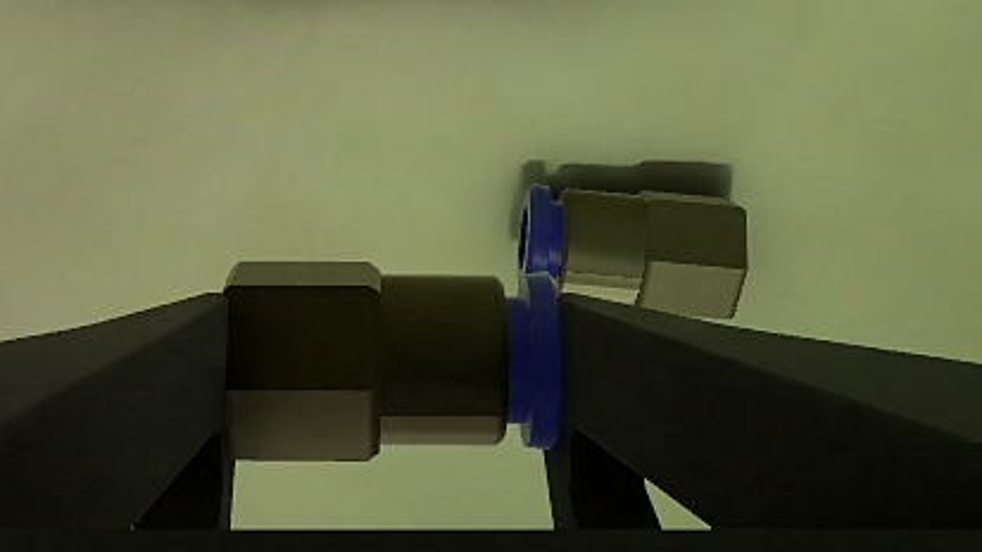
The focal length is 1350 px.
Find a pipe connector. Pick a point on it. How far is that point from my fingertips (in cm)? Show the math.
Where the fingertips would meet: at (389, 359), depth ≈ 12.3 cm
Pipe connector: at (291, 360), depth ≈ 11.2 cm
Ahead = object depth - fingertip depth = 11.2 - 12.3 = -1.1 cm
Right of the fingertips ≈ -0.9 cm
Down from the fingertips ≈ -0.2 cm
Total distance = √(ahead² + right² + down²) = √((-1.1)² + (-0.9)² + (-0.2)²) = 1.4 cm
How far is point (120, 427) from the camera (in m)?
0.070
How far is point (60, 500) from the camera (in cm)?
5.8
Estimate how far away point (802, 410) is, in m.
0.061
